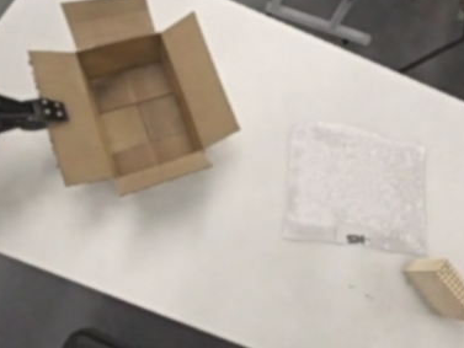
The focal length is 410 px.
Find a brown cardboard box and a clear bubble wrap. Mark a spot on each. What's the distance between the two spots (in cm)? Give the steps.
Brown cardboard box: at (149, 101), depth ≈ 73.3 cm
Clear bubble wrap: at (329, 188), depth ≈ 74.6 cm
Difference in the image plane ≈ 36.4 cm
Depth difference = 74.6 − 73.3 = 1.3 cm
Total distance = √(difference in the image plane² + depth difference²) = √(36.4² + 1.3²) = 36.4 cm
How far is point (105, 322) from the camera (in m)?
1.315
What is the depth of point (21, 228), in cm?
63.2
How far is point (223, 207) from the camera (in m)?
0.702
